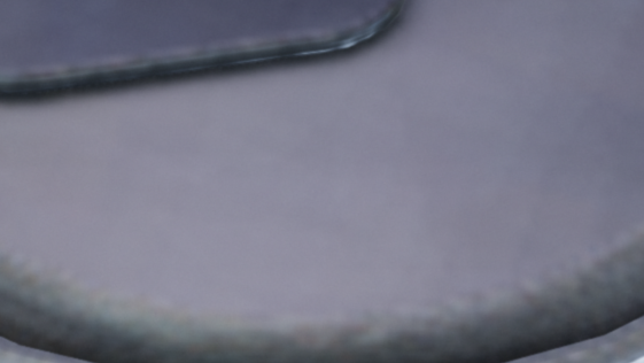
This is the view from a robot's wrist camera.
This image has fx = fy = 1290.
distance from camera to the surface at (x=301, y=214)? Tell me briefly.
Somewhere near 5.3 centimeters.
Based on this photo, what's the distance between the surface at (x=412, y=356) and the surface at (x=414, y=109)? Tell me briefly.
I'd say 1.3 centimeters.
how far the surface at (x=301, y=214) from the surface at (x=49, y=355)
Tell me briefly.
I get 1.3 centimeters.
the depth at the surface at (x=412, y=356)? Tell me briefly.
It's 4.9 centimeters away.
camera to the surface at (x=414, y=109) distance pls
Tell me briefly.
About 5.7 centimeters from the camera.
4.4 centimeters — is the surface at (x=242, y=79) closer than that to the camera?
No.
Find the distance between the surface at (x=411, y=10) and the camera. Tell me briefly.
6.2 centimeters or so.
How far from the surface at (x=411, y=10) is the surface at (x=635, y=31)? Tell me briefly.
About 1.1 centimeters apart.
